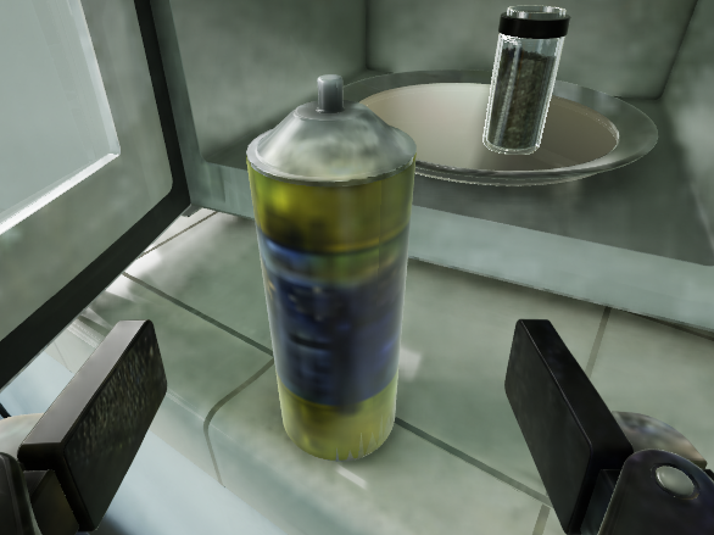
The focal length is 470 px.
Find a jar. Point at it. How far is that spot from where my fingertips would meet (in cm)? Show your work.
Where the fingertips would meet: pixel (336, 325), depth ≈ 12.1 cm
Jar: pixel (524, 124), depth ≈ 33.2 cm
Forward = object depth − fingertip depth = 33.2 − 12.1 = 21.1 cm
Right of the fingertips ≈ 12.5 cm
Down from the fingertips ≈ -11.3 cm
Total distance = √(forward² + right² + down²) = √(21.1² + 12.5² + (-11.3)²) = 27.0 cm
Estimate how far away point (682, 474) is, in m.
0.065
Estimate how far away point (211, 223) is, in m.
0.397
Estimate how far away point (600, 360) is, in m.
0.272
